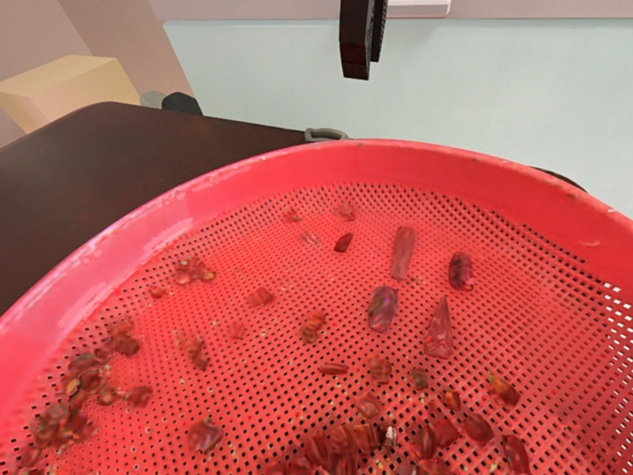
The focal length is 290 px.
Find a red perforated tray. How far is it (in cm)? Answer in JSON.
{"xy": [487, 183], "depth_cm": 28.6}
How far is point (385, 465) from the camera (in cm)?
18.1
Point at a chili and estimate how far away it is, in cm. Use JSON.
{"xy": [400, 258], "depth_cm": 27.1}
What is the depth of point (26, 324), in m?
0.214
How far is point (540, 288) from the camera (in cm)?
25.6
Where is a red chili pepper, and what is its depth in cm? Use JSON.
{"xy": [444, 345], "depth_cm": 21.7}
